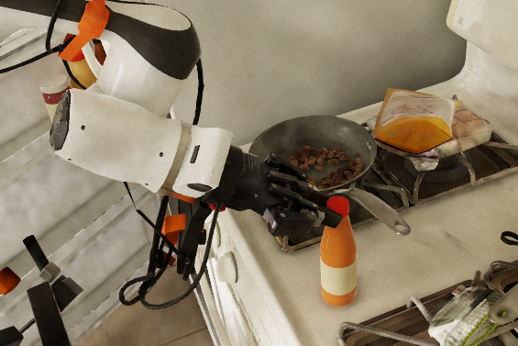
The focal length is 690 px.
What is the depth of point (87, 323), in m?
1.834
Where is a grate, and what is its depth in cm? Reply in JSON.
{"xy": [392, 180], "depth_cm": 114.3}
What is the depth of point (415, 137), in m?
1.105
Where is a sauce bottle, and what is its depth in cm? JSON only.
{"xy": [342, 290], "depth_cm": 91.8}
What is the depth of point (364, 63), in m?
1.319
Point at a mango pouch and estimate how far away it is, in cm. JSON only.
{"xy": [421, 117], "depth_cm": 111.1}
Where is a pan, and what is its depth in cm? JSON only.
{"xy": [337, 137], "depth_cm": 118.3}
